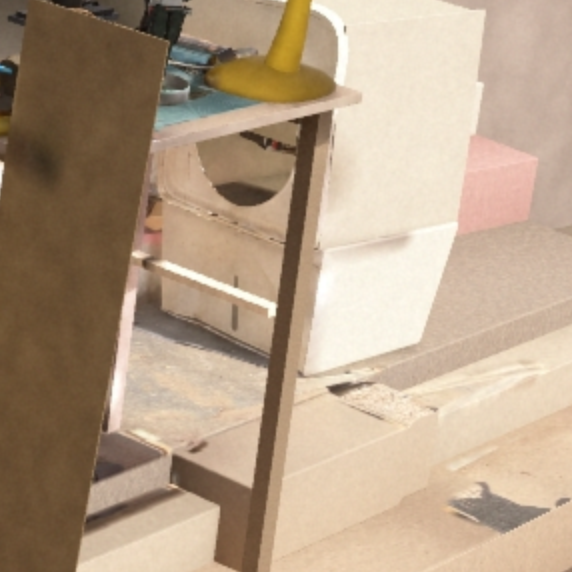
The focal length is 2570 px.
The distance between the lens and the point at (183, 229) is 5.97 m.
The point at (177, 441) and the point at (235, 57) sit about 0.91 m from each other.
In camera coordinates, the point at (483, 563) has a depth of 5.63 m.
